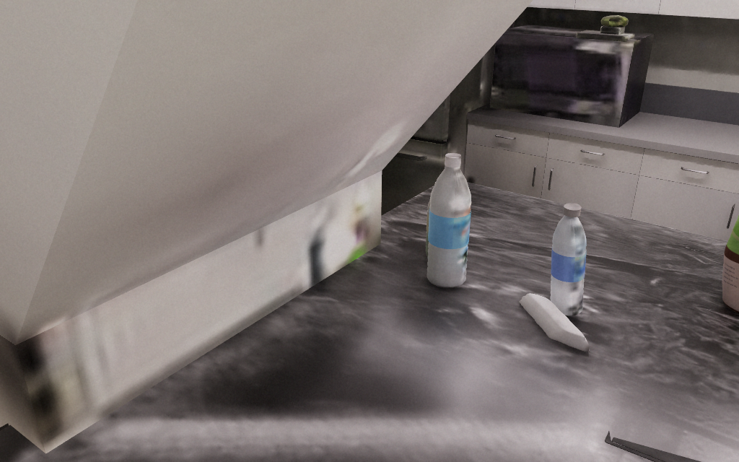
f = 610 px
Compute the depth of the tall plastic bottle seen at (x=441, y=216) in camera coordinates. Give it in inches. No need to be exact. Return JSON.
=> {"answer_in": 46}
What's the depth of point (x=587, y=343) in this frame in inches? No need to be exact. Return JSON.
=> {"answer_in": 41}
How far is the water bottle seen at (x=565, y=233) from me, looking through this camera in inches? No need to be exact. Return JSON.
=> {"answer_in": 43}
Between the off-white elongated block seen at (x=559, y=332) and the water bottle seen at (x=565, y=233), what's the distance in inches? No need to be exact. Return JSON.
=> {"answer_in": 7}
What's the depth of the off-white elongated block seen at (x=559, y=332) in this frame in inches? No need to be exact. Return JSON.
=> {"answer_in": 42}
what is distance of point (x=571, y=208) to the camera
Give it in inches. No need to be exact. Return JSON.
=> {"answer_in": 42}
